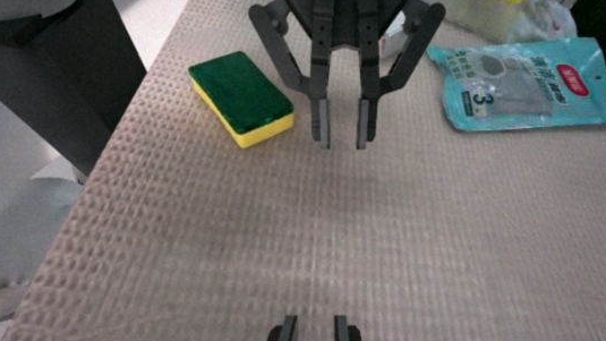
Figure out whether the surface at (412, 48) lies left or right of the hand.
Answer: Right
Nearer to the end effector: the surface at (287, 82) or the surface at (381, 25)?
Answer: The surface at (287, 82)
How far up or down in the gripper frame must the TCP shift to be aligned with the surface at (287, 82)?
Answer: Up: 6.0 inches
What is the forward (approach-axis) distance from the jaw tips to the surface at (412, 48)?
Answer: Approx. 1.8 inches
